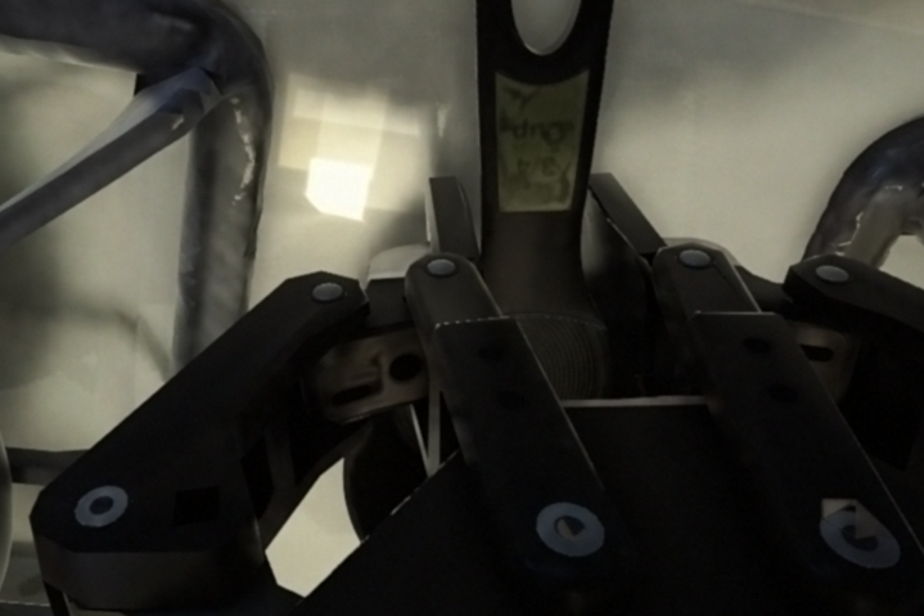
State whether the burner grate at (230,106) appears left or right of the gripper.
Options: right | left
Answer: left
What is the distance between the camera and the burner grate at (230,106)?
Options: 37.1 cm | 79.5 cm | 17.3 cm
Answer: 17.3 cm
